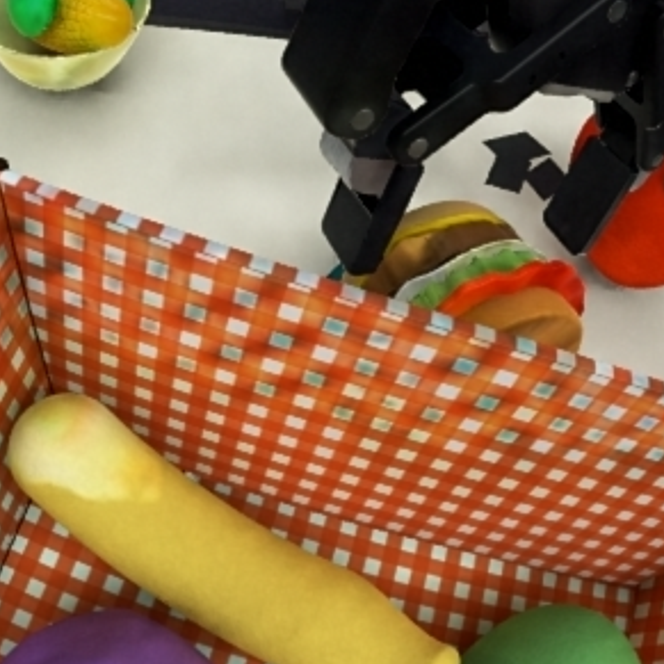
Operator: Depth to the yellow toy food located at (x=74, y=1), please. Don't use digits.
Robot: two hundred forty-four millimetres
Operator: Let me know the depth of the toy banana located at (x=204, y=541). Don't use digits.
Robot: one hundred eighty-one millimetres
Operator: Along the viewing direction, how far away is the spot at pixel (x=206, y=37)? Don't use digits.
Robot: three hundred twenty-eight millimetres
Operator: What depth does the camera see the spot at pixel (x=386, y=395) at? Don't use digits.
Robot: one hundred seventy-six millimetres
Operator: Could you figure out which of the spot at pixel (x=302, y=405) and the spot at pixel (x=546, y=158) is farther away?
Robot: the spot at pixel (x=546, y=158)
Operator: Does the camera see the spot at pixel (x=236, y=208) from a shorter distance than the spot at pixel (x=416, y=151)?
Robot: no
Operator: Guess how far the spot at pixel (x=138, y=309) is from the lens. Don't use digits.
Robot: one hundred sixty-eight millimetres
